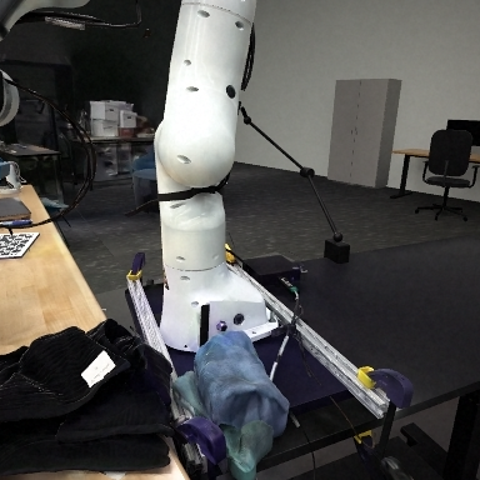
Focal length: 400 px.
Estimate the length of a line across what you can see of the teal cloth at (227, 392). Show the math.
True span ≈ 17.5 cm
Opposite edges: (198, 349), (267, 452)
Span in pixels = sqrt((267 - 198)^2 + (452 - 349)^2) = 124 px
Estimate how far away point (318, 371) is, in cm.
65.4
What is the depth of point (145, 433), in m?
0.443
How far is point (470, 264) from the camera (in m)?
1.181
